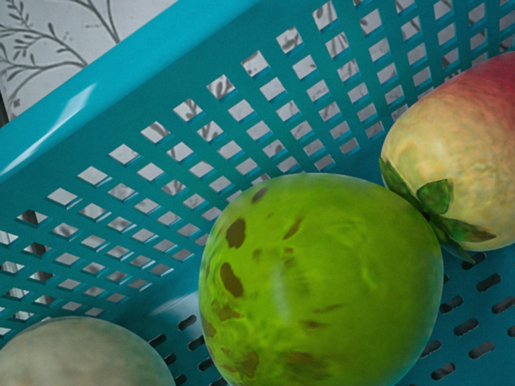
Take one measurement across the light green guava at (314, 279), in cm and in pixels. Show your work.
True size ≈ 7.0 cm
Edges: (199, 279), (443, 279)
Size in the image = 443 - 199 = 244 px
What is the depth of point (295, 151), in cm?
18.8
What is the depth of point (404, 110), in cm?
22.1
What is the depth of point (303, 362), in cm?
14.7
